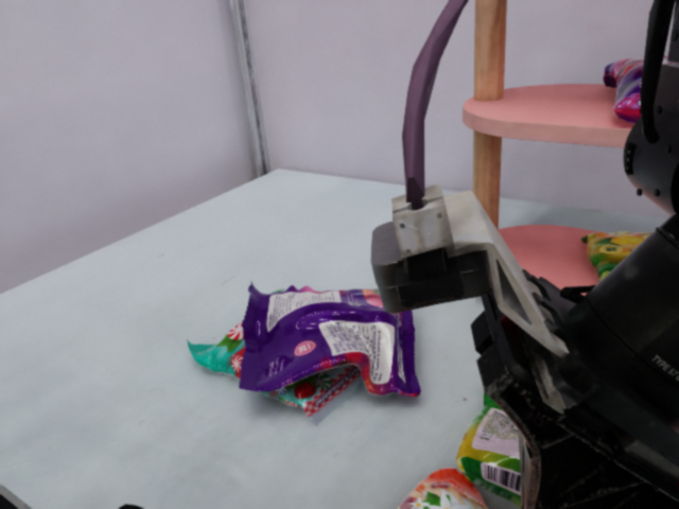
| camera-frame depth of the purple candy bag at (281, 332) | 48.3 centimetres |
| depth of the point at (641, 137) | 26.6 centimetres |
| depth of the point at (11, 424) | 47.6 centimetres |
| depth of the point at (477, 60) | 55.0 centimetres |
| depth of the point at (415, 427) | 43.3 centimetres |
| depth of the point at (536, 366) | 20.2 centimetres |
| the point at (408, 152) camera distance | 18.1 centimetres |
